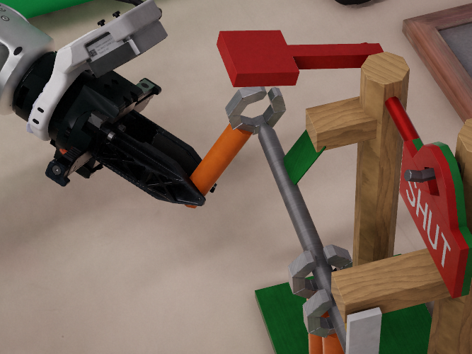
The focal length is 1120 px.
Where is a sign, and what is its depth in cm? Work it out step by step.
Location: (438, 204)
Edge pixels: (418, 138), (458, 297)
Apparent size = √((458 - 418)² + (297 - 138)²) = 164 px
True size ≈ 7.5 cm
Distance from the camera = focal length × true size / apparent size = 1120 × 7.5 / 164 = 51.2 cm
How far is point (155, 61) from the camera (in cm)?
94.3
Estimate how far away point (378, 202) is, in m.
0.66
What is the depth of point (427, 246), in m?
0.52
